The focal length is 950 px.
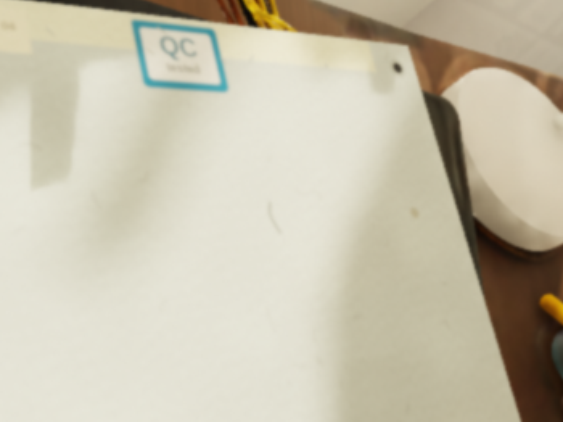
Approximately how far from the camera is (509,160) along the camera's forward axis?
0.511 m

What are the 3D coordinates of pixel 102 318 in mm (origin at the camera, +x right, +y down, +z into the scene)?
(-41, 24, 212)

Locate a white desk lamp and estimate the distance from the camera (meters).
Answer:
(523, 181), 0.511 meters

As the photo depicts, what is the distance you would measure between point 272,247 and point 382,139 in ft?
0.198

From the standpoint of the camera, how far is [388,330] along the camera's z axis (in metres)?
0.262

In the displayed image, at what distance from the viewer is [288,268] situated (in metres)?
0.249

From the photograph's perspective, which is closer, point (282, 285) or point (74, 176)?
point (74, 176)

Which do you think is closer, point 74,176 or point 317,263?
point 74,176

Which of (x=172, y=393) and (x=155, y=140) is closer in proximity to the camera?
(x=172, y=393)

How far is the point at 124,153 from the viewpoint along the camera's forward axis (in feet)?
0.759

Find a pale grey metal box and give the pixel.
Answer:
(150,303)

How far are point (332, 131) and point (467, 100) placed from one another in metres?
0.254

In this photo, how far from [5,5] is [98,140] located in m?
0.040

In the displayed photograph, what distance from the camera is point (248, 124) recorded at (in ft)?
0.850

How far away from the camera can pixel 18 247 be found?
8.10 inches

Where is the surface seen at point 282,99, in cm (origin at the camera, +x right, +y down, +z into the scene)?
(0.0, -3.2, 27.0)

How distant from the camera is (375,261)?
0.881 ft

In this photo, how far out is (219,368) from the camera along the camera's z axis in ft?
0.740

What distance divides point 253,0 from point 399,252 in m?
0.110
